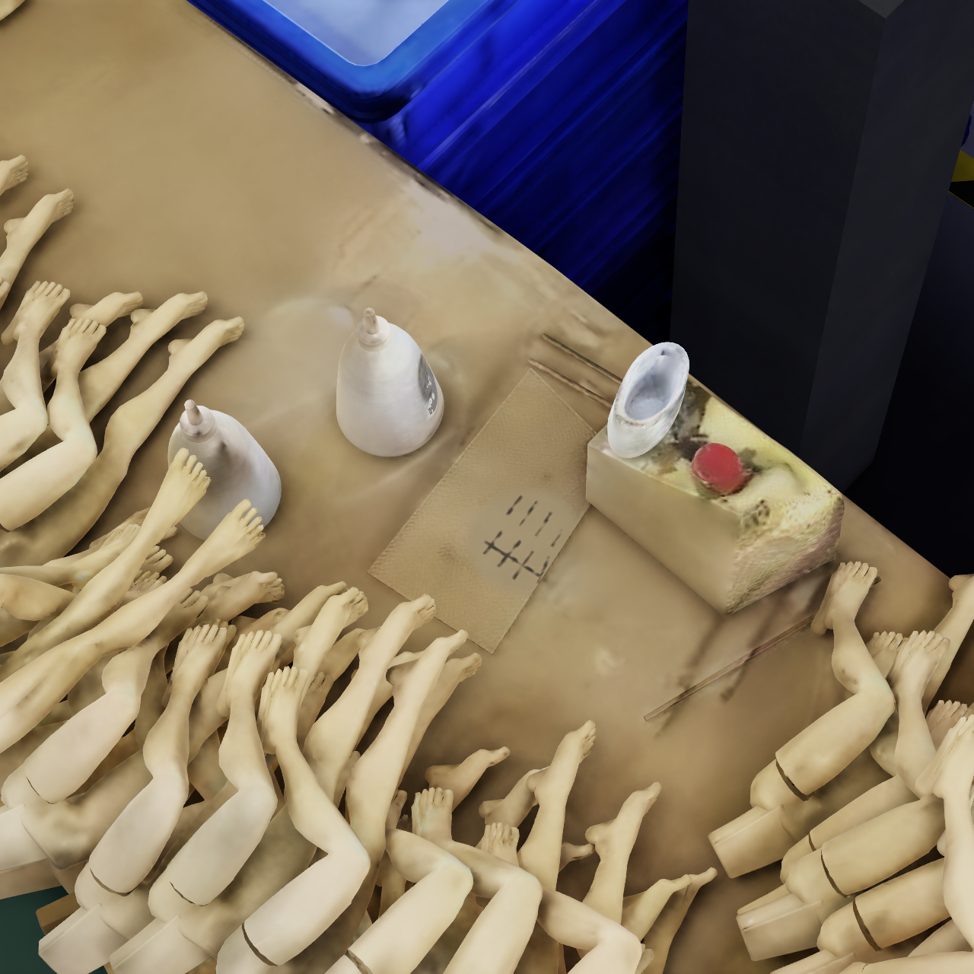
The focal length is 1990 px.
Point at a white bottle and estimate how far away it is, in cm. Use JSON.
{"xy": [398, 405], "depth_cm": 97.4}
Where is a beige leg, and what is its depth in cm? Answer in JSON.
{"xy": [560, 915], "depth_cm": 81.3}
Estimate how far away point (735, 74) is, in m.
1.270
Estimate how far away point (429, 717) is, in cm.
92.9
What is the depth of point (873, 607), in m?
0.965
